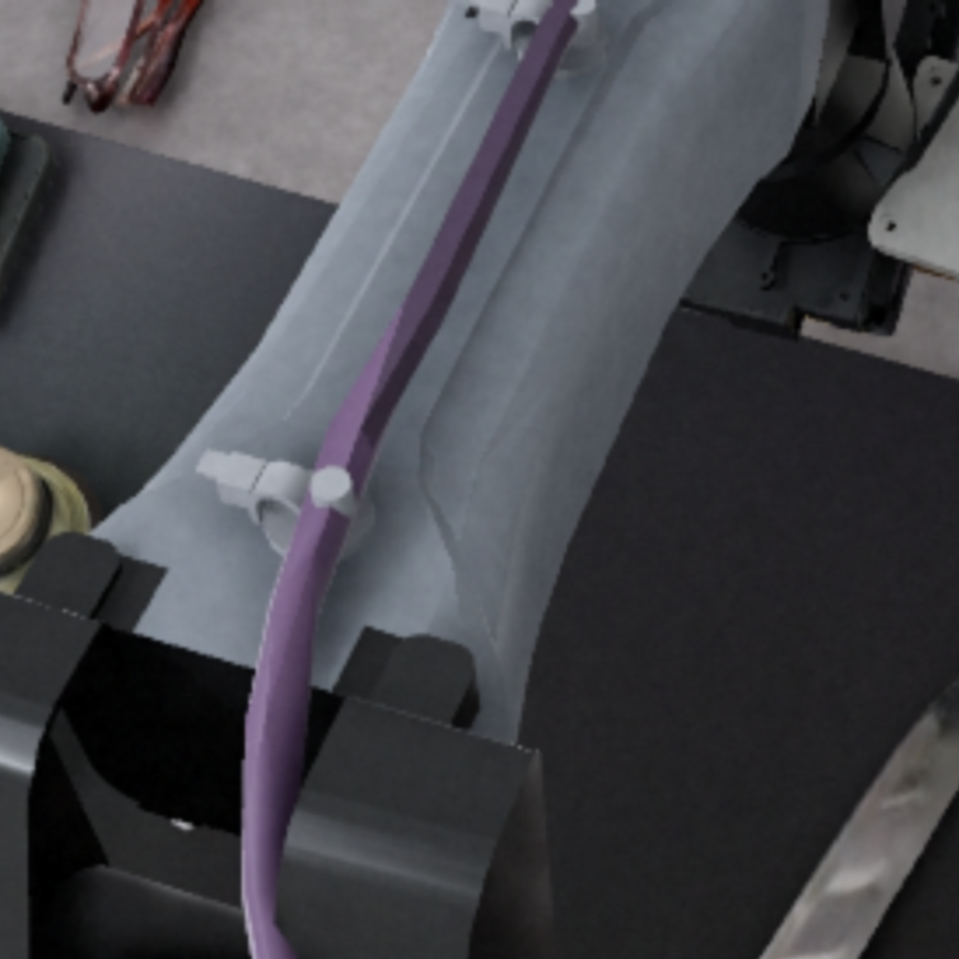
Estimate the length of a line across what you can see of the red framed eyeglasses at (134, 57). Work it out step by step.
Real size ~ 3.7 cm
Opposite edges: (66, 57), (177, 57)
Size in pixels = 177 - 66 = 111 px
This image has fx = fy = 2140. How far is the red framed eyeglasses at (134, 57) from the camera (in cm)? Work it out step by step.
Distance = focal length * real size / size in pixels = 2140 * 3.7 / 111 = 71.3 cm
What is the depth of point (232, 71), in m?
0.737
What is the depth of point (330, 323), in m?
0.316
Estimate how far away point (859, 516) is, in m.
0.658
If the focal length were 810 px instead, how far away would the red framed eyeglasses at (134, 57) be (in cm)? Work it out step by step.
Distance = focal length * real size / size in pixels = 810 * 3.7 / 111 = 27.0 cm
